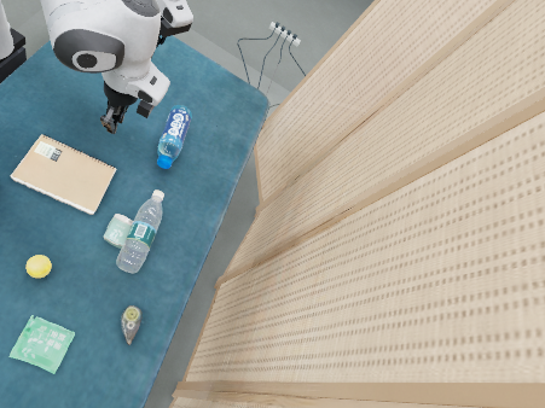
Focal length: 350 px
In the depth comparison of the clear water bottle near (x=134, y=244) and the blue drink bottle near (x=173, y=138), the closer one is the clear water bottle.
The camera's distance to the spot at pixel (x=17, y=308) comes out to 635 millimeters.
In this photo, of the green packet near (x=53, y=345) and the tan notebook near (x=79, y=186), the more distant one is the tan notebook.
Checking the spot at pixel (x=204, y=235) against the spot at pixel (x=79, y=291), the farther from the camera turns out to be the spot at pixel (x=204, y=235).
